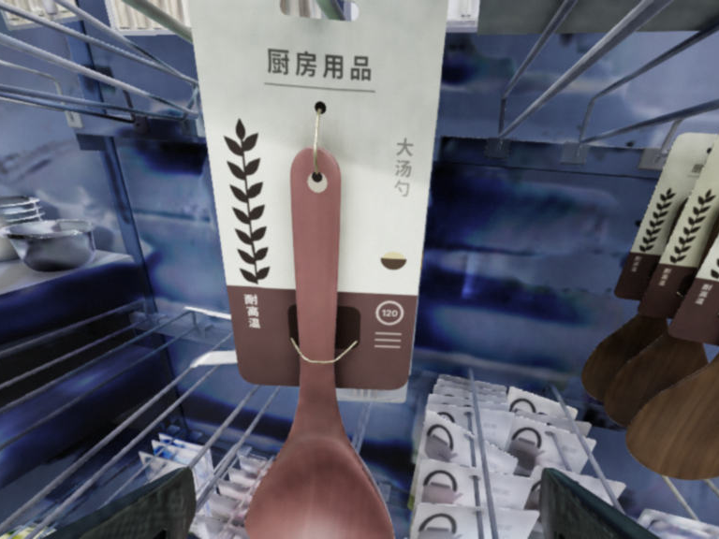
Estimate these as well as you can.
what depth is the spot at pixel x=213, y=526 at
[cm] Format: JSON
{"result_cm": 50.5}

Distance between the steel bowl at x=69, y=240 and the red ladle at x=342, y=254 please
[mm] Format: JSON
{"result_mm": 580}

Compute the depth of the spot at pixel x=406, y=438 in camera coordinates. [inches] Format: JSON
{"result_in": 21.4}

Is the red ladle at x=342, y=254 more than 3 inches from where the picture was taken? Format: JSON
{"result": true}

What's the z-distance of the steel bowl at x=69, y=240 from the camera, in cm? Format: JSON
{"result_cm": 49.7}

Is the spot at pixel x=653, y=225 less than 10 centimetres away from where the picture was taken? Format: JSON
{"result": false}

